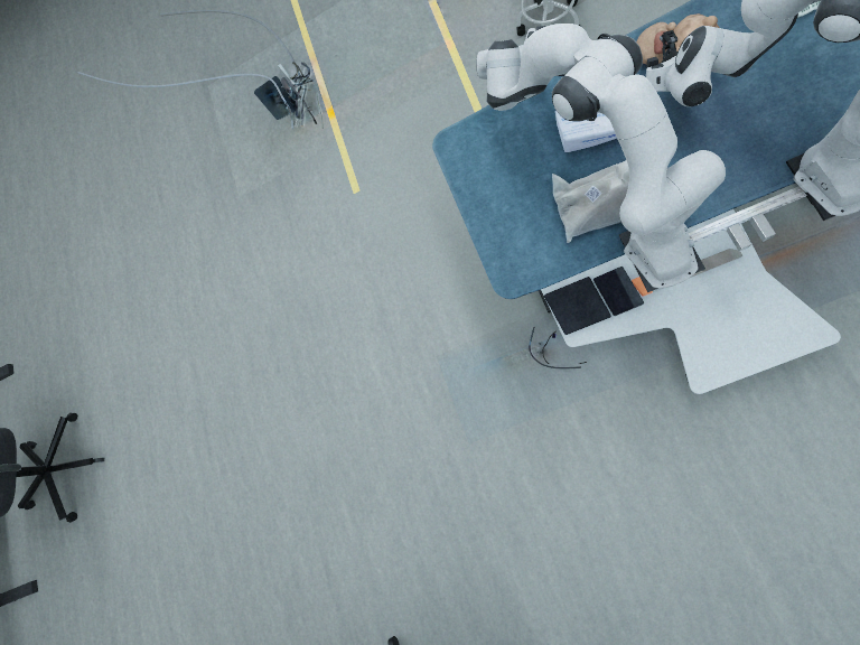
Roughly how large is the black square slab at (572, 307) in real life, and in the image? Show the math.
Physical size ~ 20.1 cm
Edges: (554, 315), (599, 296)
Size in the image = sqrt((599 - 554)**2 + (315 - 296)**2) = 49 px
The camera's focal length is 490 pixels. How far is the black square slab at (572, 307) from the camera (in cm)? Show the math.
Distance from the camera = focal length * physical size / size in the image = 490 * 20.1 / 49 = 201.0 cm
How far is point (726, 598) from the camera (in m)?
1.906
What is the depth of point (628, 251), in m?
1.522
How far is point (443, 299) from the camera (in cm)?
248.4
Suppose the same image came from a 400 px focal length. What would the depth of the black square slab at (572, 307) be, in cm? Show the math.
Distance from the camera = focal length * physical size / size in the image = 400 * 20.1 / 49 = 164.1 cm
